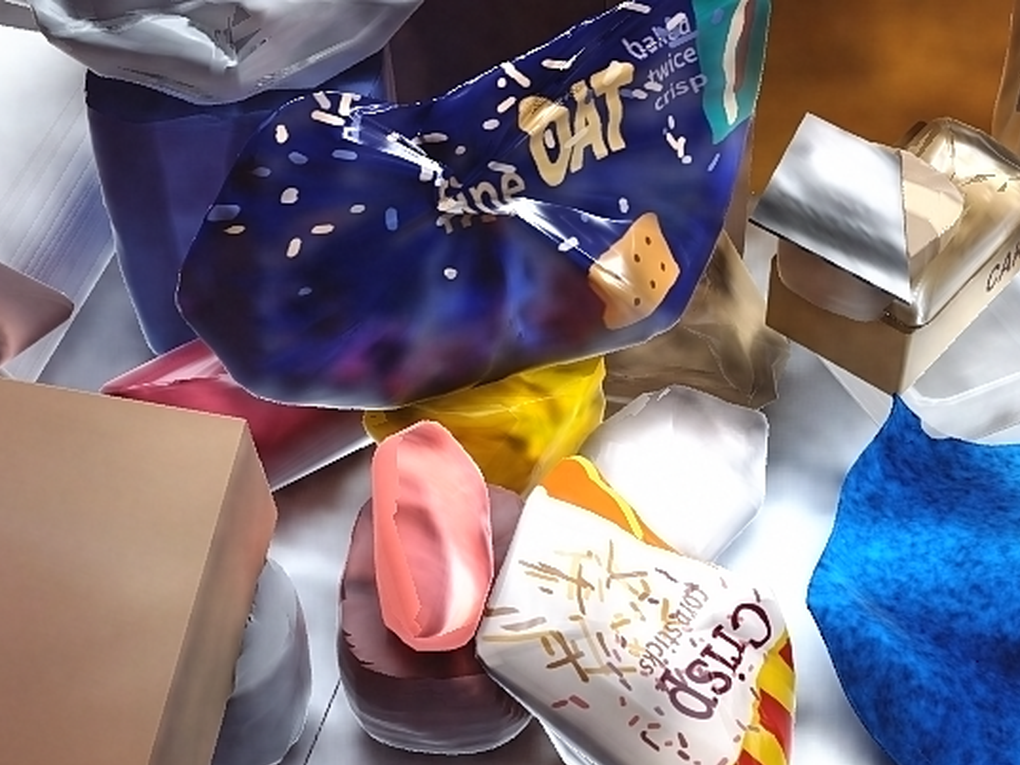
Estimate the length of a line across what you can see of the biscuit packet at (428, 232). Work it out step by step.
Physical span ≈ 24.7 cm
Endpoints: (178, 307), (746, 139)
Span in the image = √((746 - 178)² + (307 - 139)²) = 592 px
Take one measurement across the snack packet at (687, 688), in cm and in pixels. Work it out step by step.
Physical span ≈ 13.7 cm
Endpoints: (503, 563), (791, 759)
Span in the image = √((791 - 503)² + (759 - 563)²) = 348 px
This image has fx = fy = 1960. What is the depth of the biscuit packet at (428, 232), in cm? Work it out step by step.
Depth = focal length · physical span / span in the image = 1960 · 24.7 / 592 = 81.8 cm
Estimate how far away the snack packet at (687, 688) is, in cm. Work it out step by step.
Depth = focal length · physical span / span in the image = 1960 · 13.7 / 348 = 77.2 cm
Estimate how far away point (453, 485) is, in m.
0.76
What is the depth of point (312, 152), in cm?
74.7
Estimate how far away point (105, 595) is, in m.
0.66
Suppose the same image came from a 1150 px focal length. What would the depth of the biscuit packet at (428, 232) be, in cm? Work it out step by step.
Depth = focal length · physical span / span in the image = 1150 · 24.7 / 592 = 48.0 cm
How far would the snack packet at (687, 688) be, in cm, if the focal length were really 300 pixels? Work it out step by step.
Depth = focal length · physical span / span in the image = 300 · 13.7 / 348 = 11.8 cm
